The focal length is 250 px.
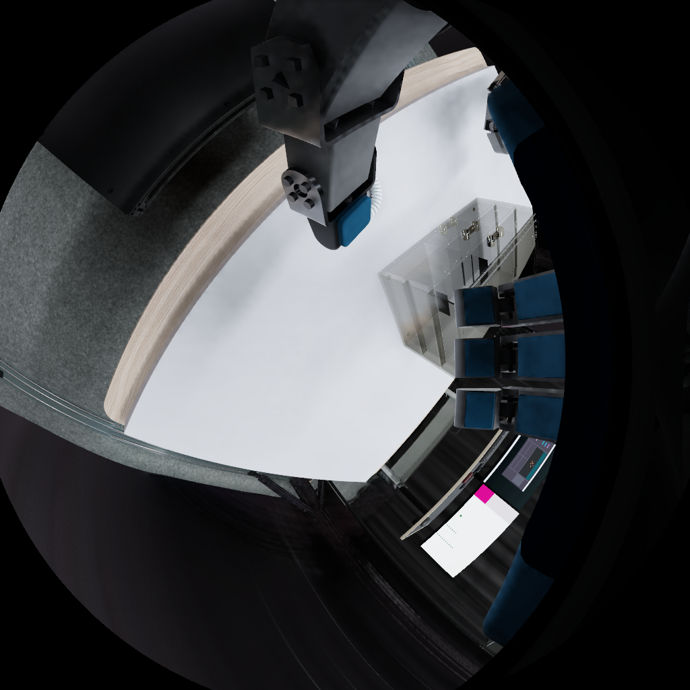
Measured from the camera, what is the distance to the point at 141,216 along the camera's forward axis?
0.509 metres

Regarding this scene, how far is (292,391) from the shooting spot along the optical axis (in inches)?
11.21

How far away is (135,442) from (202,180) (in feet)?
3.330

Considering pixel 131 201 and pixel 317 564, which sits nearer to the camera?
pixel 131 201

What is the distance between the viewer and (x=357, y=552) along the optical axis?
1.036 meters

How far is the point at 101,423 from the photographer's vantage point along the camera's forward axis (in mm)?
629

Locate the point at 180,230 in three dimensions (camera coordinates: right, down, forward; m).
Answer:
(-0.496, -0.345, 0.605)

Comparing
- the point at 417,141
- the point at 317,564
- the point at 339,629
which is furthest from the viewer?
the point at 317,564

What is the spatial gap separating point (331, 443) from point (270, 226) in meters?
0.317

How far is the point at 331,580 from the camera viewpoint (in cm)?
104.7

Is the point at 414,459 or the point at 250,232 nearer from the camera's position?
the point at 250,232

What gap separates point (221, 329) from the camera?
0.671 ft

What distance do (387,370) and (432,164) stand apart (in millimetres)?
294

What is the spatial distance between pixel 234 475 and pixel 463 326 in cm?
143.3

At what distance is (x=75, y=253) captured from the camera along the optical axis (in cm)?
41.0

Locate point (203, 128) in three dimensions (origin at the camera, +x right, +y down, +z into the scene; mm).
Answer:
(-241, -368, 272)

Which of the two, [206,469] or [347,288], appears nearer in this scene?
[347,288]

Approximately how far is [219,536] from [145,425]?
115.7 centimetres

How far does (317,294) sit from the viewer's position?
0.807 ft

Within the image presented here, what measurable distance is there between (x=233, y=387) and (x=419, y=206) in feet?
0.955

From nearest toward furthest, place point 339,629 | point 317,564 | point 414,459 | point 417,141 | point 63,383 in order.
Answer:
1. point 417,141
2. point 63,383
3. point 339,629
4. point 317,564
5. point 414,459

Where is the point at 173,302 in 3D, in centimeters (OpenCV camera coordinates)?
(-14.9, -3.7, 18.5)

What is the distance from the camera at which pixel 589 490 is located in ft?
0.091
